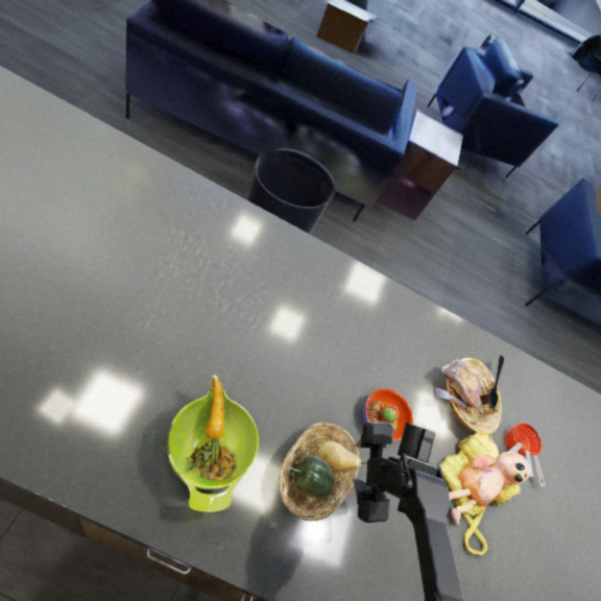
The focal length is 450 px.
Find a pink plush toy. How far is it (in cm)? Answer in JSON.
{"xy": [496, 477], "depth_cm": 110.4}
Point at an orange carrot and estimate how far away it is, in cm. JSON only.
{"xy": [217, 414], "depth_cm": 96.7}
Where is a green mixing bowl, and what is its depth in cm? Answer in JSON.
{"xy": [198, 416], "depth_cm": 100.5}
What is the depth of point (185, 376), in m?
1.07
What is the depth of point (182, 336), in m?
1.12
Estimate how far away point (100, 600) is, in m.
1.51
